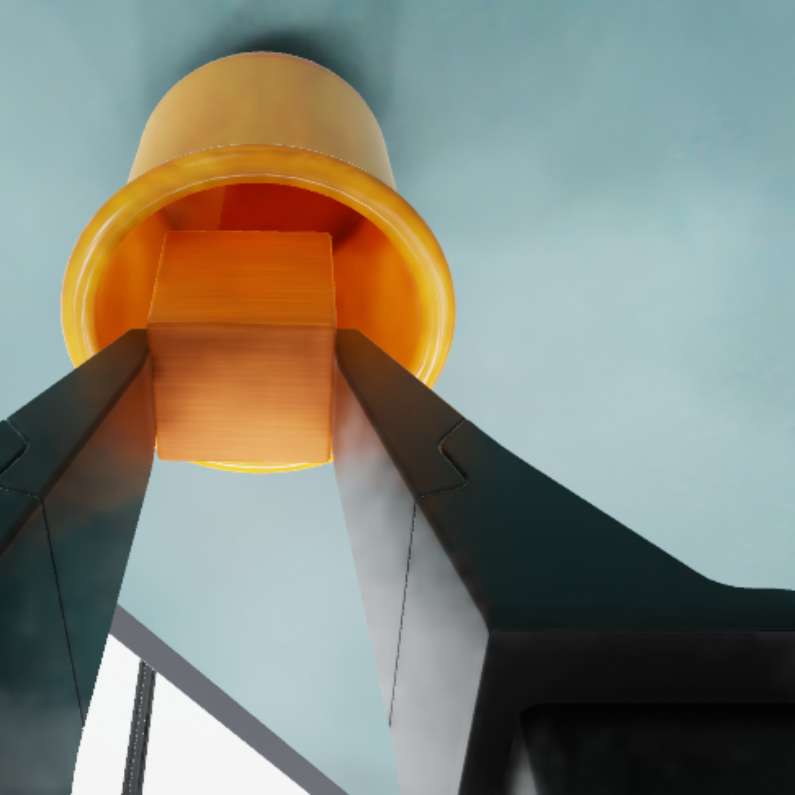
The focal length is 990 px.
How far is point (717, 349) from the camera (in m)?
0.231
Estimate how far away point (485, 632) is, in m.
0.074
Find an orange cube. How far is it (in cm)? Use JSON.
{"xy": [226, 339], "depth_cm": 13.3}
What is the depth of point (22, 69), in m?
0.196
